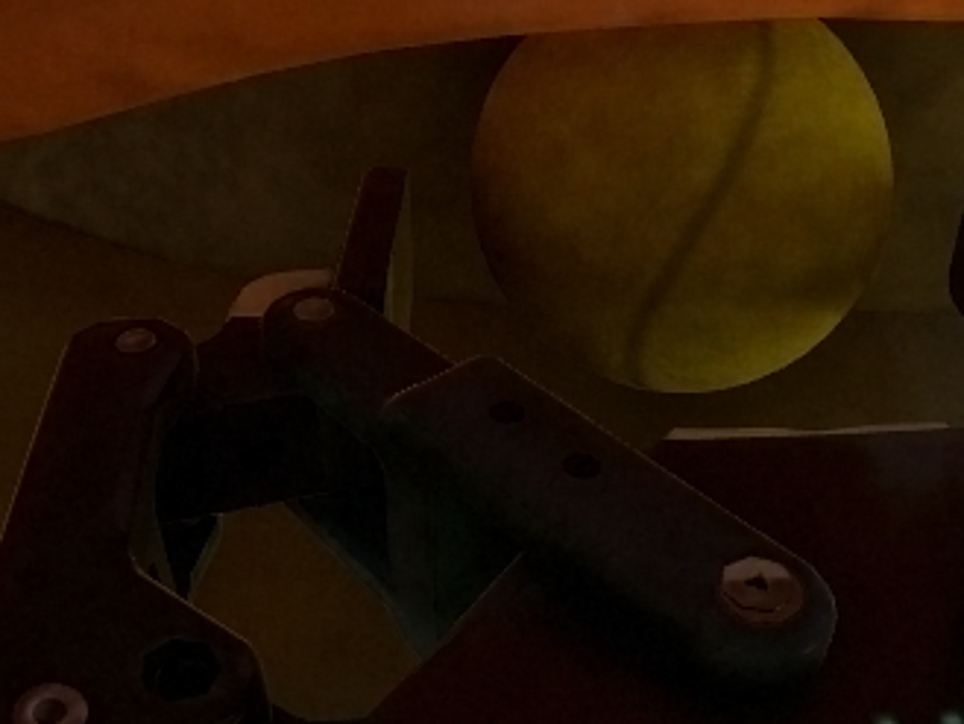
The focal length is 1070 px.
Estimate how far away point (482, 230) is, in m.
0.15
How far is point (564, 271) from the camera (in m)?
0.14
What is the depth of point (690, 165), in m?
0.13
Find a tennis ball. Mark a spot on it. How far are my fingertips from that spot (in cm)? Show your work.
Where the fingertips would meet: pixel (685, 187), depth: about 16.9 cm
Tennis ball: pixel (719, 221), depth: about 13.1 cm
Ahead = object depth - fingertip depth = 13.1 - 16.9 = -3.8 cm
Right of the fingertips: about -0.3 cm
Down from the fingertips: about 0.6 cm
Distance = sqrt(ahead^2 + right^2 + down^2) = sqrt((-3.8)^2 + (-0.3)^2 + 0.6^2) = 3.9 cm
